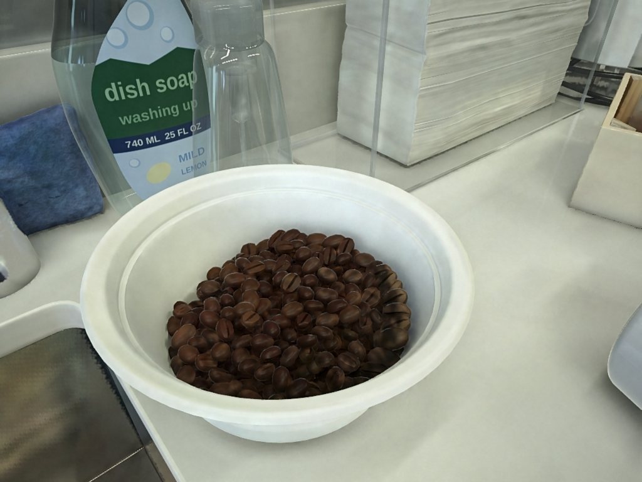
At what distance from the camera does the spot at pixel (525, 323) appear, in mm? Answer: 243
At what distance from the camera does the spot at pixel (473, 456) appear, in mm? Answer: 186
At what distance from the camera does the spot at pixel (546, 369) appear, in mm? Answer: 220
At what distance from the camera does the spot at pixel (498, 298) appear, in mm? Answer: 258
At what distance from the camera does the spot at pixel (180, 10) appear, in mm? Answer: 257
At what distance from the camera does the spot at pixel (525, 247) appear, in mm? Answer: 295
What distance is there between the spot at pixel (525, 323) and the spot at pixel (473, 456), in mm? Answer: 85
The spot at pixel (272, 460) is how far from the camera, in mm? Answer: 183
